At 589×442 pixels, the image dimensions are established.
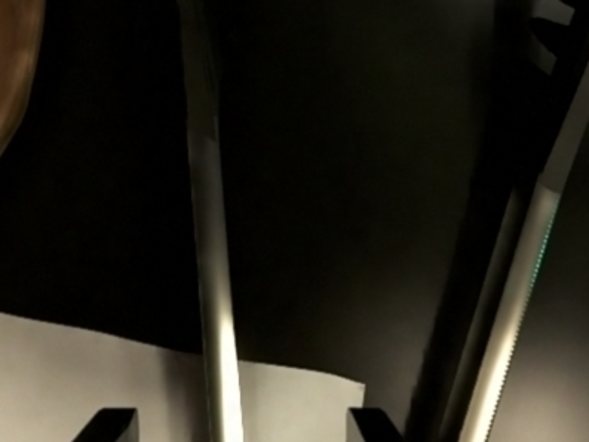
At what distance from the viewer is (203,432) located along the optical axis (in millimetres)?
201

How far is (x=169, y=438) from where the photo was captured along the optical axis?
201 mm

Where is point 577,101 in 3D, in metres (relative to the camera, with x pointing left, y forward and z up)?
(-0.066, 0.180, 0.028)

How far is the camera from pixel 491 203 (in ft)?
0.68

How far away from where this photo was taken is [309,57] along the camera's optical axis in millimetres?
206

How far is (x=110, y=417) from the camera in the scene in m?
0.12

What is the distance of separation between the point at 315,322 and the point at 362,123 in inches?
2.16

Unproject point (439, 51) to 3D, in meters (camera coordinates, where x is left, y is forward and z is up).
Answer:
(-0.039, 0.208, 0.046)

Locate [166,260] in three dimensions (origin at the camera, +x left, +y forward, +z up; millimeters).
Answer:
(34, 203, -10)

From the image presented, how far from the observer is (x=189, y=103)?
177 millimetres

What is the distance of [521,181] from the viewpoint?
0.20 m

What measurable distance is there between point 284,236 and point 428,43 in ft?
0.21

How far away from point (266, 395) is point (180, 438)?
0.03m

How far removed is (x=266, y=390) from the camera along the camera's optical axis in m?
0.20

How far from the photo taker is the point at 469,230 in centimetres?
20.8

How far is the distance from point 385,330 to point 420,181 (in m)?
0.04
